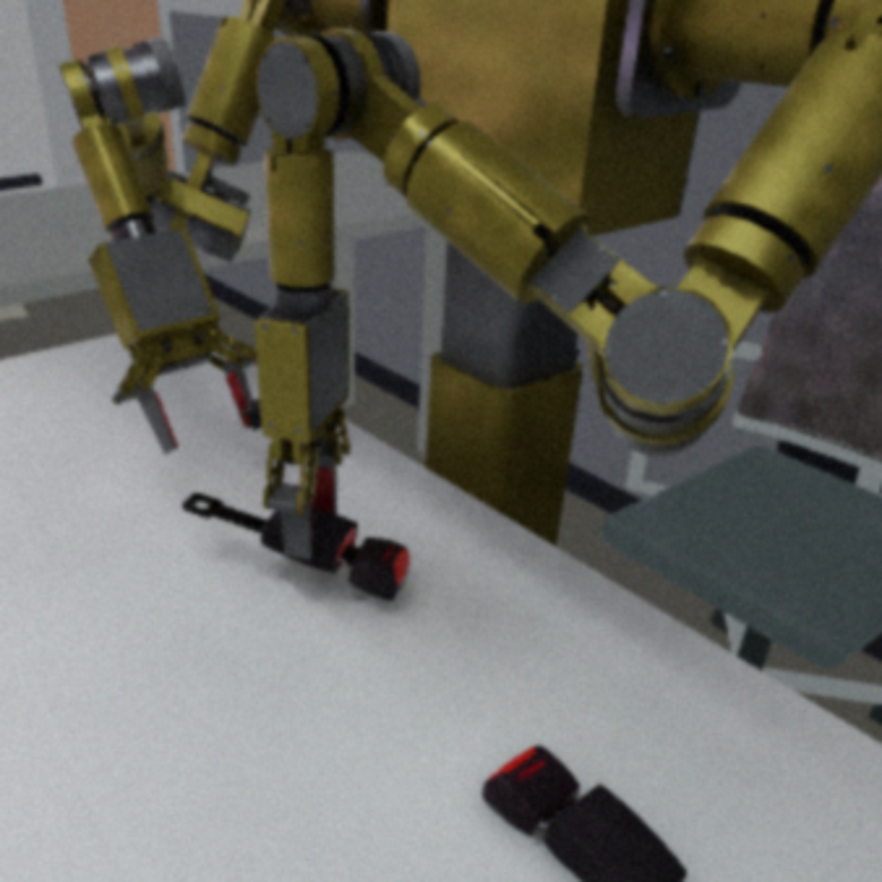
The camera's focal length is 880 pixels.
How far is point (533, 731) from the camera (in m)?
0.65
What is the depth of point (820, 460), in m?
1.74
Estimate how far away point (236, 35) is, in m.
1.07
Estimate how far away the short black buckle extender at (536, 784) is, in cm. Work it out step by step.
Real size ~ 5.5 cm
Opposite edges: (502, 819), (560, 761)
Size in the image = sqrt((560 - 502)**2 + (819 - 761)**2) = 82 px
Depth = focal length * real size / size in the image = 880 * 5.5 / 82 = 59.0 cm
